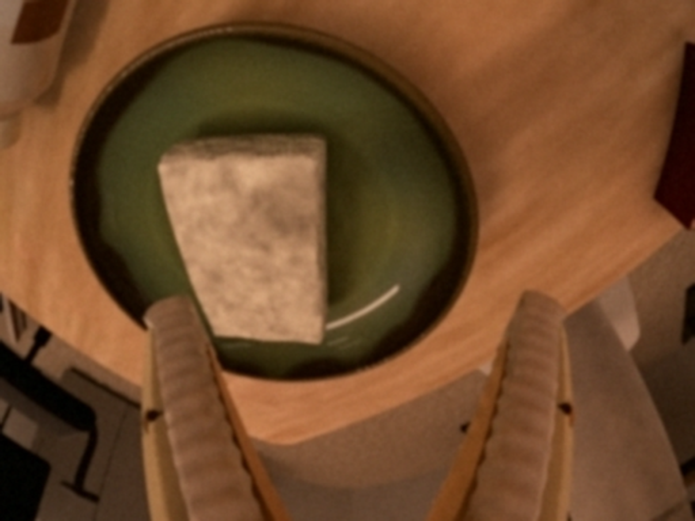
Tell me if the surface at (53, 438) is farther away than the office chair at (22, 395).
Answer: yes
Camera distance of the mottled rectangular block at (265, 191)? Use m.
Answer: I'd say 0.119 m.
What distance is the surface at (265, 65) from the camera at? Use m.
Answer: It's 0.107 m away.
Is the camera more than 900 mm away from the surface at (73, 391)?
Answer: yes
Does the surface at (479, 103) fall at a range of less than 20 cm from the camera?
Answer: yes
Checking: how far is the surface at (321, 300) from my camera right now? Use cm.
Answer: 15.4 cm, roughly.
